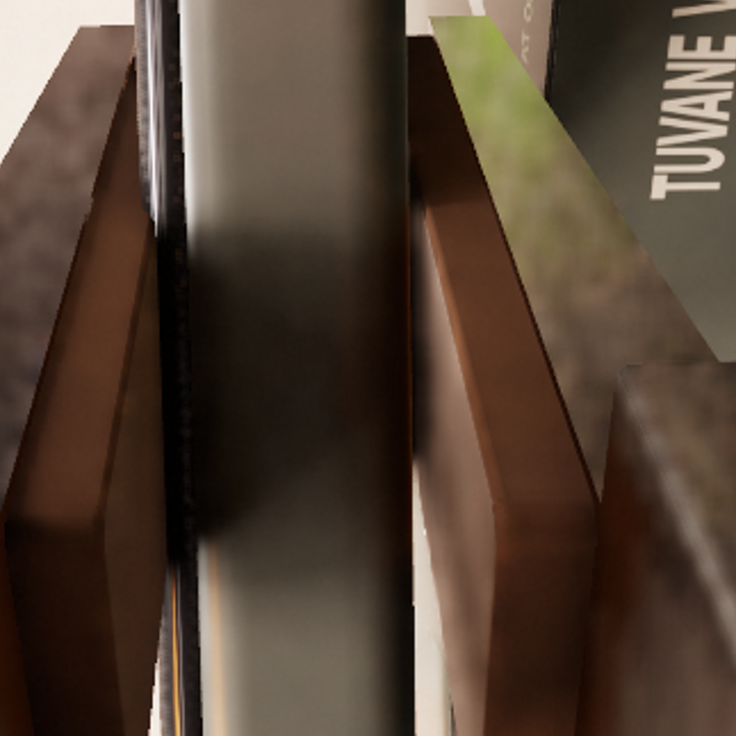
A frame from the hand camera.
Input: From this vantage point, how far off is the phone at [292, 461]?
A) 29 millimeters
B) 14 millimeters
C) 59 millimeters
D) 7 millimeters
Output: C) 59 millimeters
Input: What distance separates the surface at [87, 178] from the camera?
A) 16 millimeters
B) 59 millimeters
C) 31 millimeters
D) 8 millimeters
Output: B) 59 millimeters
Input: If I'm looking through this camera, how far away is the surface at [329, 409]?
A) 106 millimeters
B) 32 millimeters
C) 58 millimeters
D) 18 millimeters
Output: C) 58 millimeters
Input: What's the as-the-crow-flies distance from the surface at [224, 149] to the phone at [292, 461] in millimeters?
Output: 14 millimeters
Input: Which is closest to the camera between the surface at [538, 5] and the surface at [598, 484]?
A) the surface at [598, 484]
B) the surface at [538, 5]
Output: A) the surface at [598, 484]
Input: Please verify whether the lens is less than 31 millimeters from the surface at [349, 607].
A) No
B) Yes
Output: A) No
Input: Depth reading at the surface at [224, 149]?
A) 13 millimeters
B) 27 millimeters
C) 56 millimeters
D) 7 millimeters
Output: C) 56 millimeters
